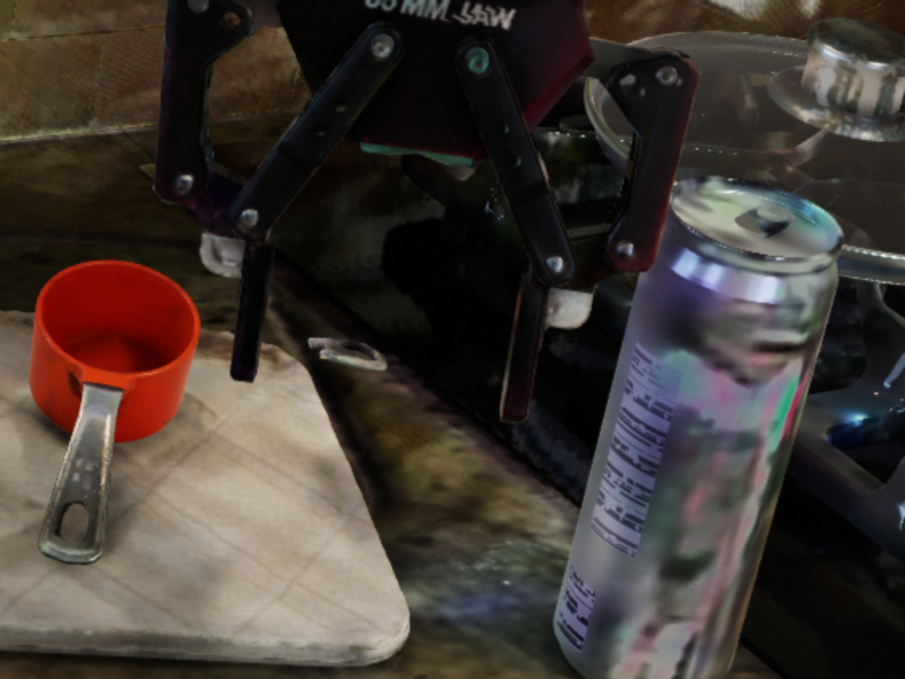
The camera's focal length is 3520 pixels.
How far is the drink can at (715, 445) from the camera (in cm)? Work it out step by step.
Physical size ≈ 5.7 cm
Opposite edges: (604, 414), (787, 465)
Size in pixels = √((787 − 604)² + (465 − 414)²) = 190 px
Distance = focal length × physical size ÷ size in pixels = 3520 × 5.7 ÷ 190 = 105.6 cm
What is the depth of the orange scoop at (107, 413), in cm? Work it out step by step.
Physical size ≈ 4.3 cm
Opposite edges: (37, 406), (170, 420)
Size in pixels = √((170 − 37)² + (420 − 406)²) = 134 px
Distance = focal length × physical size ÷ size in pixels = 3520 × 4.3 ÷ 134 = 113.0 cm
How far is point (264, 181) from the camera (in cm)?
92.9
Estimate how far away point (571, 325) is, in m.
0.942
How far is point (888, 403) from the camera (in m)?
1.221
